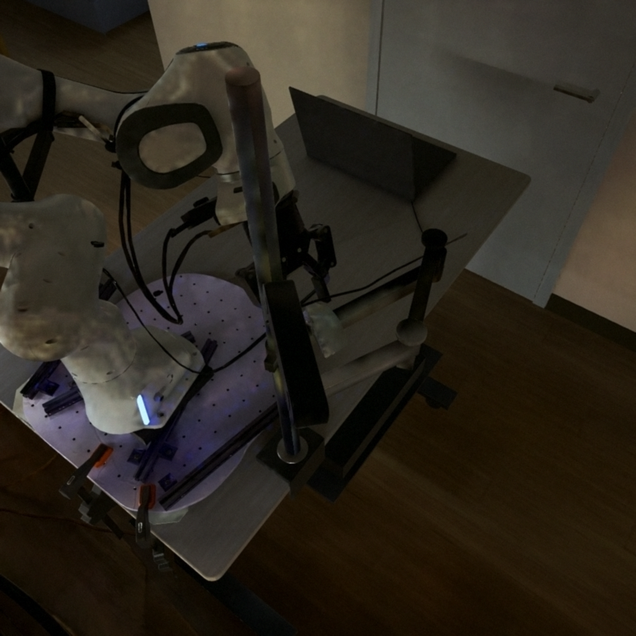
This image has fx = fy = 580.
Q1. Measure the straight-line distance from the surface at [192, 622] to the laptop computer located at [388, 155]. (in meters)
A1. Looks like 1.53 m.

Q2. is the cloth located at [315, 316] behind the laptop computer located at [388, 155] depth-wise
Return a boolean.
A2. False

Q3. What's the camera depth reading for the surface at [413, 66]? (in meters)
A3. Around 2.20 m.

